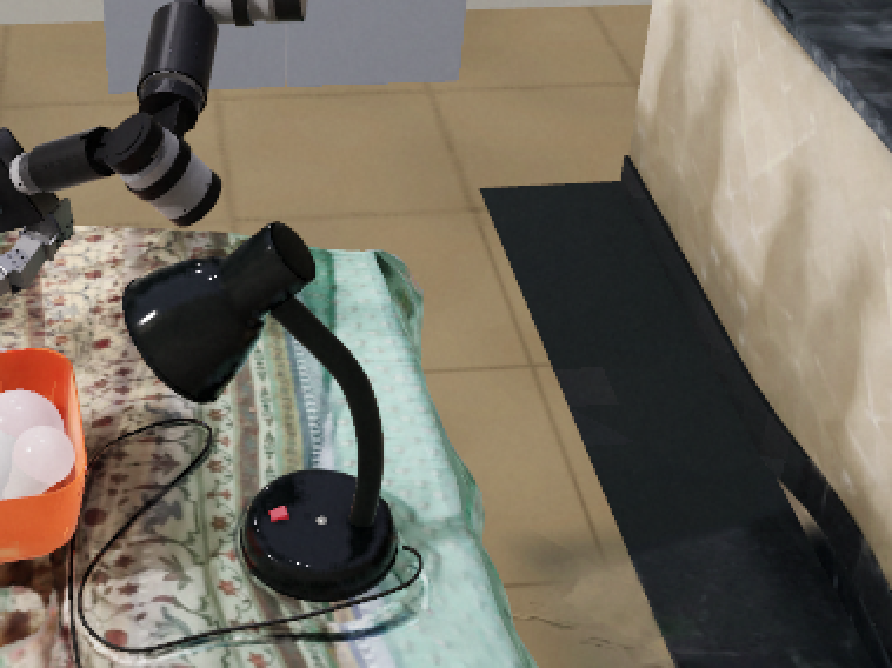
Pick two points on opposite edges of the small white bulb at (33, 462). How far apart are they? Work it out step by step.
Physical span ≈ 5.7 cm
Edge pixels: (12, 458), (70, 471)
Span in the image = sqrt((70 - 12)^2 + (471 - 458)^2) = 59 px
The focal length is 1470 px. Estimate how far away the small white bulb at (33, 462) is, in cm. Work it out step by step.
Depth = focal length * physical span / span in the image = 1470 * 5.7 / 59 = 142.0 cm
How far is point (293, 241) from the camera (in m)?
1.285
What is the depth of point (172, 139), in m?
1.409
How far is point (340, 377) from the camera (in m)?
1.328
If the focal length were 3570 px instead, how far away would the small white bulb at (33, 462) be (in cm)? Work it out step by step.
Depth = focal length * physical span / span in the image = 3570 * 5.7 / 59 = 344.9 cm
